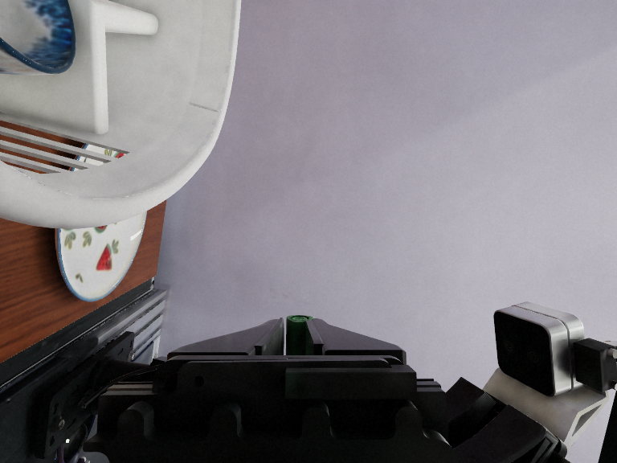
camera range to the surface at (78, 264) (cm) = 43.7
the surface at (516, 127) depth value (cm) = 77.7
depth at the surface at (83, 186) (cm) = 16.3
